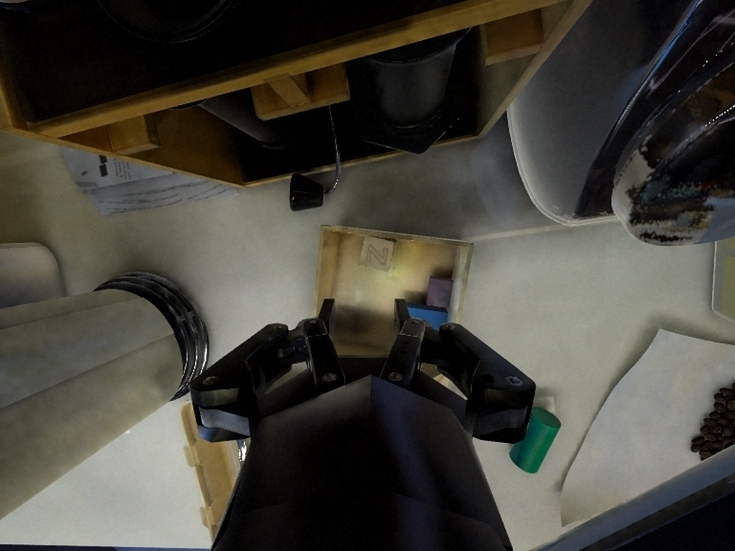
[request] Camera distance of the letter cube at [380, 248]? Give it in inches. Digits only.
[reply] 11.2
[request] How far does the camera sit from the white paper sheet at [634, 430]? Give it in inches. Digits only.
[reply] 12.2
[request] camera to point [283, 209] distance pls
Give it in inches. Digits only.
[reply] 12.9
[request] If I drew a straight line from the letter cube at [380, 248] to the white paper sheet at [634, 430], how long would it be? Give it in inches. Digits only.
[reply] 12.7
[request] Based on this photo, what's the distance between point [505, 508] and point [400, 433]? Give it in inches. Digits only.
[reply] 15.3
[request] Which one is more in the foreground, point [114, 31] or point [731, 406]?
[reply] point [114, 31]
